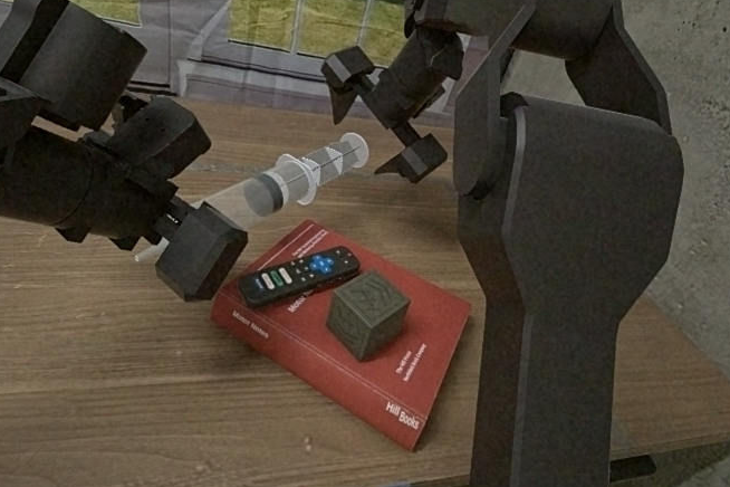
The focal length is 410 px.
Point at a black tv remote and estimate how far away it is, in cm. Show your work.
Pixel: (320, 275)
Edges: (241, 295), (356, 256)
Span in pixels = sqrt((356 - 241)**2 + (295 - 256)**2) = 121 px
Physical span ~ 13.5 cm
Depth = focal length * physical span / span in pixels = 410 * 13.5 / 121 = 45.7 cm
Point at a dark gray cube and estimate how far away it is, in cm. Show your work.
Pixel: (361, 306)
Edges: (337, 338), (393, 285)
Span in pixels = sqrt((393 - 337)**2 + (338 - 285)**2) = 77 px
Physical span ~ 7.4 cm
Depth = focal length * physical span / span in pixels = 410 * 7.4 / 77 = 39.4 cm
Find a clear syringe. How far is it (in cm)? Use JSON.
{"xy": [234, 204], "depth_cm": 40.1}
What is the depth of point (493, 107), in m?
0.16
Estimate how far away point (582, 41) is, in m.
0.20
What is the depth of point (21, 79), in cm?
21.9
